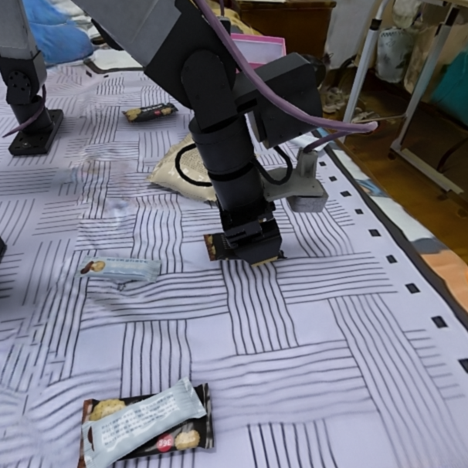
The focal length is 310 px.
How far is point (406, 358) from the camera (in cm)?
34.5
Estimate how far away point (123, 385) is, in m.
0.326
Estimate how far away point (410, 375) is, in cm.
33.3
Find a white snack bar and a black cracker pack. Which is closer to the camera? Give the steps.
White snack bar: at (135, 422), depth ≈ 27.5 cm
Black cracker pack: at (167, 108), depth ≈ 77.0 cm
Compare the depths: 27.5 < 77.0
Closer to the camera: white snack bar
